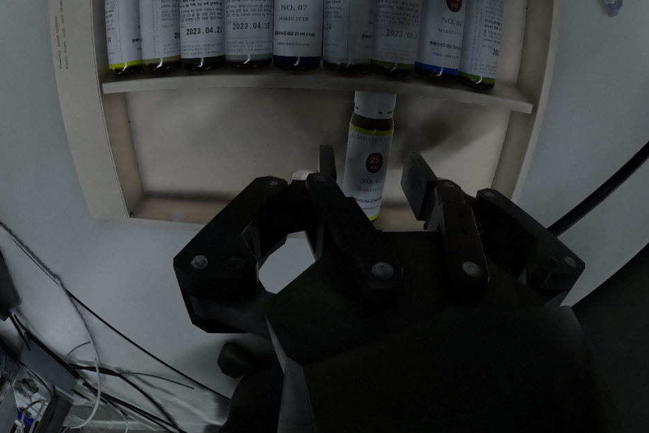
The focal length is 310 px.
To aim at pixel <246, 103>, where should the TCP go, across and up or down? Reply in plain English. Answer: Needs 6.8 centimeters left and 2.9 centimeters up to point at pixel <246, 103>.
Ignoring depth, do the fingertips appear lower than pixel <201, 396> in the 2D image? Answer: No.
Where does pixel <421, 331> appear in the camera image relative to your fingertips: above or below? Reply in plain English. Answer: In the camera image, pixel <421, 331> is below the fingertips.
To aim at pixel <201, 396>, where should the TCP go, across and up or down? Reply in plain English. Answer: Needs 18.8 centimeters left and 38.4 centimeters down to point at pixel <201, 396>.
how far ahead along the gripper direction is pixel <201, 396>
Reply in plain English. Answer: Around 1.3 centimeters to go.
